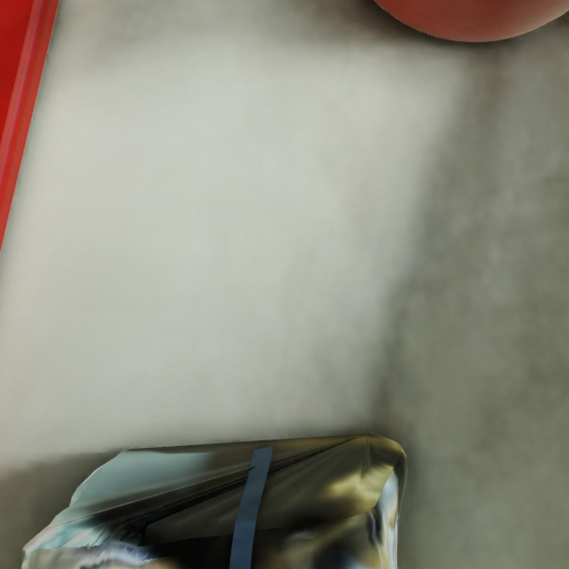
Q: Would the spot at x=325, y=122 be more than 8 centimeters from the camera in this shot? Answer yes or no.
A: yes
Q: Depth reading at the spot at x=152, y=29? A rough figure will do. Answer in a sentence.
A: It's roughly 14 centimeters from the lens.
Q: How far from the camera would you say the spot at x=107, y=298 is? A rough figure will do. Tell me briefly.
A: Somewhere near 15 centimeters.
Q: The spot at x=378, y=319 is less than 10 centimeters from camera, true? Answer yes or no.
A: no
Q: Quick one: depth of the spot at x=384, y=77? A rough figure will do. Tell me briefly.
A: About 15 centimeters.
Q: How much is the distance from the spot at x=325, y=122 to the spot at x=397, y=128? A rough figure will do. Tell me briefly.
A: About 2 centimeters, straight-line.
